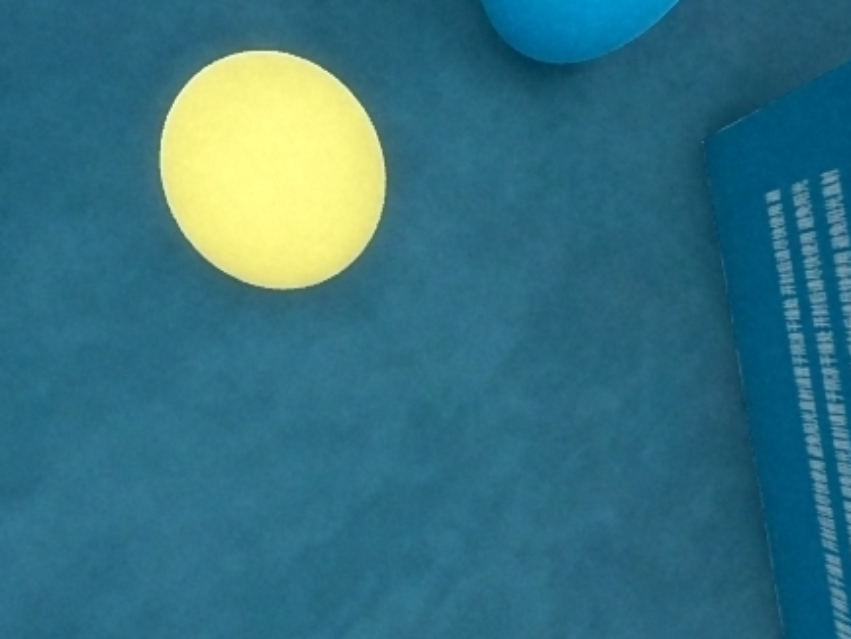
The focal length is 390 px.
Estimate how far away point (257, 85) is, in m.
0.07
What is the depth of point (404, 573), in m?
0.12
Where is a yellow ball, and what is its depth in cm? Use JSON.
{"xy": [259, 147], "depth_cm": 6.5}
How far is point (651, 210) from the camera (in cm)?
13.8
